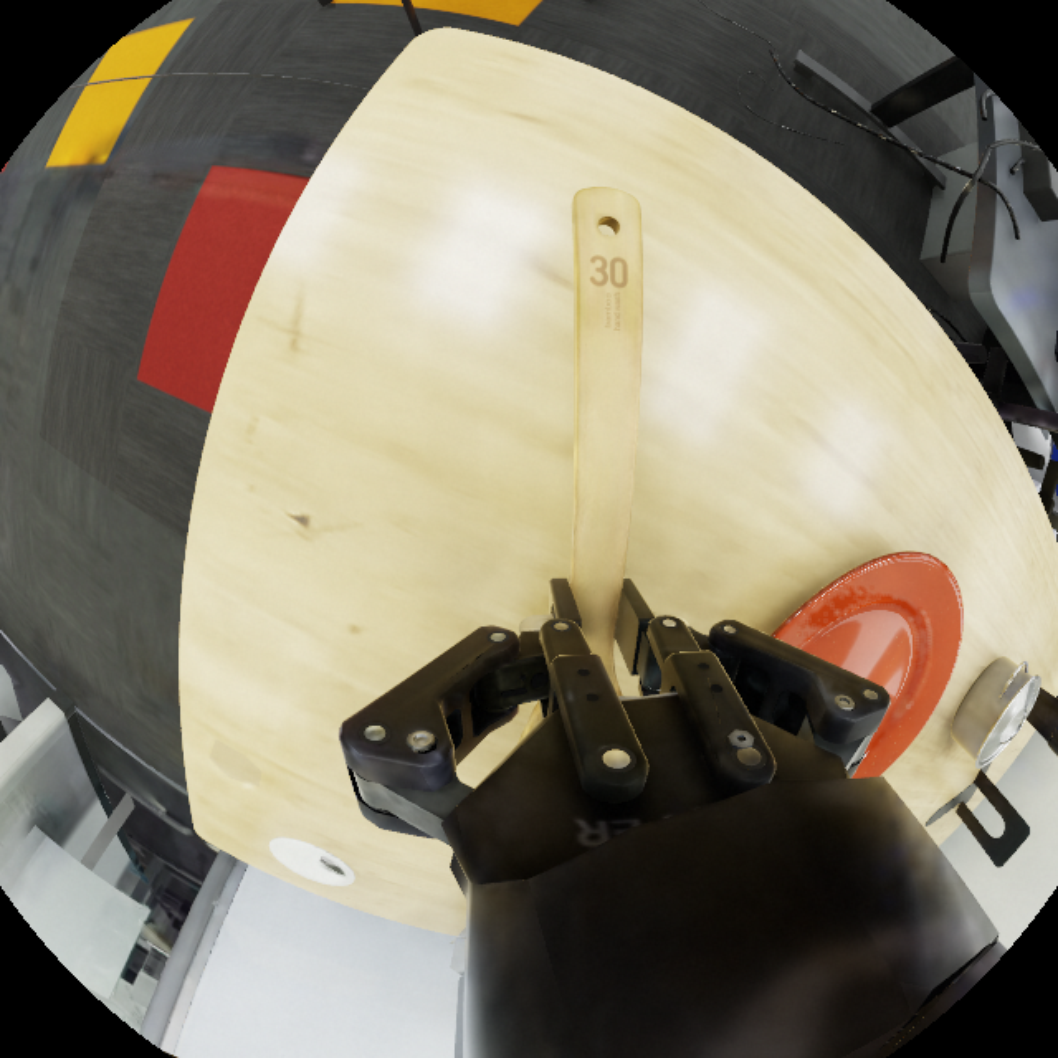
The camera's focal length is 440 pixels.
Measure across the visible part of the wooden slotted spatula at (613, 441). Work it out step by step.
Actual size ≈ 2.2 cm
Edge pixels: (574, 441), (638, 441)
Apparent size = 638 − 574 = 64 px
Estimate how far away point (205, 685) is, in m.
0.24
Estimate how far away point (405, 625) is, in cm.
22.9
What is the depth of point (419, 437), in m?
0.20
